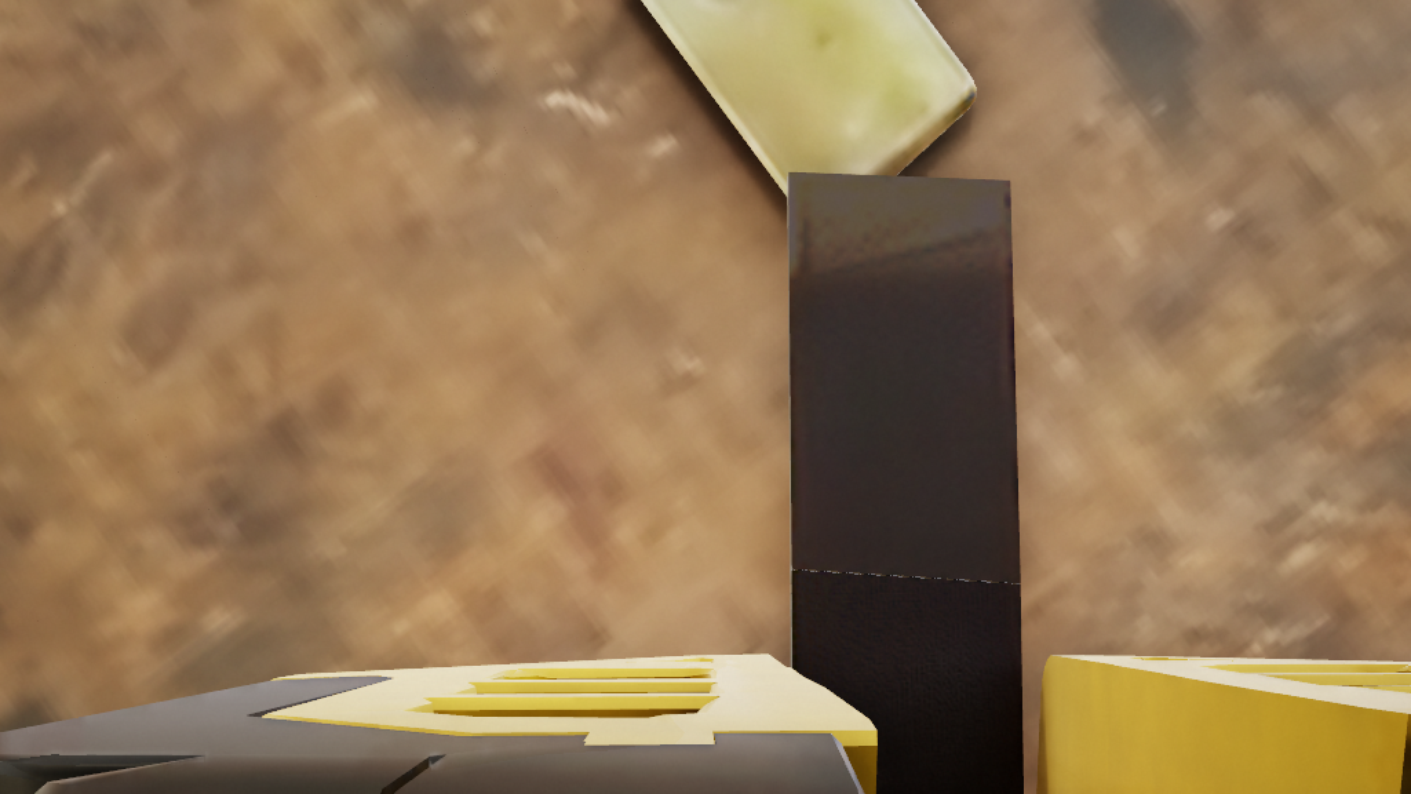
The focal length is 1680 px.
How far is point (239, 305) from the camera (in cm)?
14.6
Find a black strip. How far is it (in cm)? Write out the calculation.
Pixel: (939, 407)
Edges: (789, 484), (1018, 481)
Apparent size = √((1018 − 789)² + (484 − 481)²) = 229 px
Real size ≈ 1.5 cm
Depth = focal length × real size ÷ apparent size = 1680 × 1.5 ÷ 229 = 11.0 cm
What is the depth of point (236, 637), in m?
0.145
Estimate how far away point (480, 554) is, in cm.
14.6
